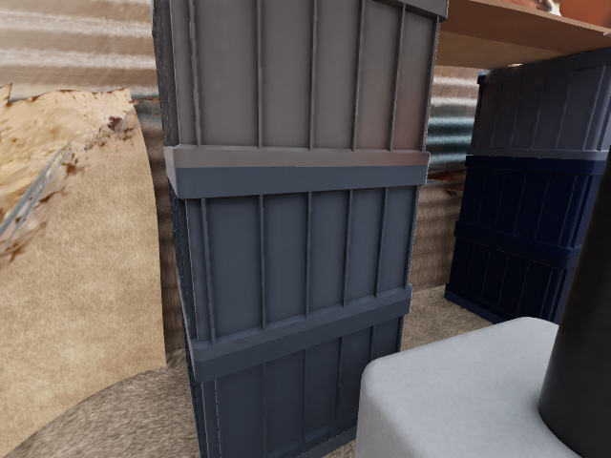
1. The crate at (264, 244) — how wide is it in reality (cm)? Round it.
28 centimetres
2. What depth would a depth sensor at the camera report for the crate at (264, 244) (cm)? Round it.
45 centimetres
